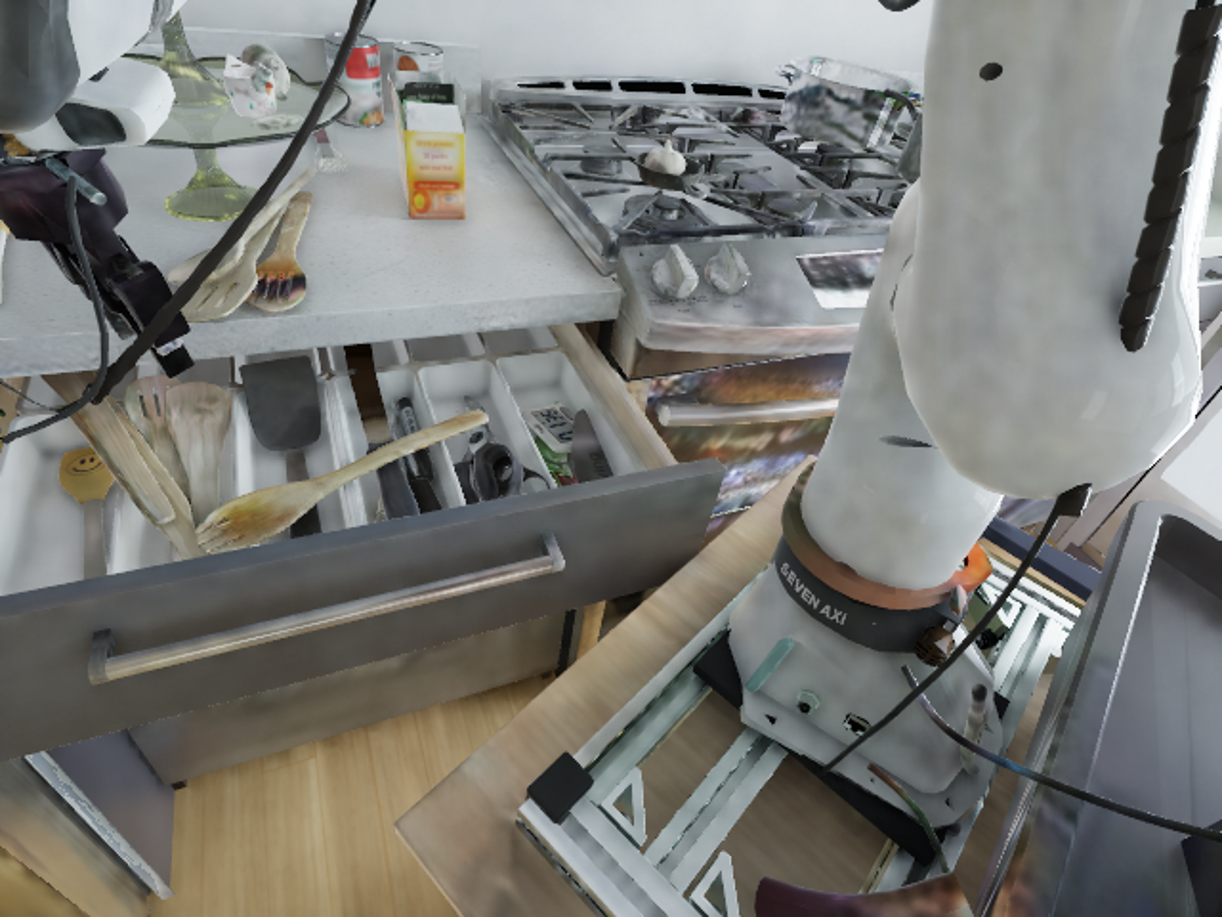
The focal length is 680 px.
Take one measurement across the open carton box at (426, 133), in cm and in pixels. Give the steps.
True size ≈ 19.4 cm
Edges: (426, 72), (426, 219)
Apparent size = 219 - 72 = 147 px
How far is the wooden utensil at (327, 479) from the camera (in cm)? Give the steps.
True size ≈ 27.2 cm
Edges: (200, 544), (463, 412)
Apparent size = √((463 - 200)² + (544 - 412)²) = 294 px
Distance = focal length · true size / apparent size = 680 · 27.2 / 294 = 62.9 cm
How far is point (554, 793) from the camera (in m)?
0.460
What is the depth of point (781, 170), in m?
1.272
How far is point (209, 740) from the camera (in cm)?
104.6
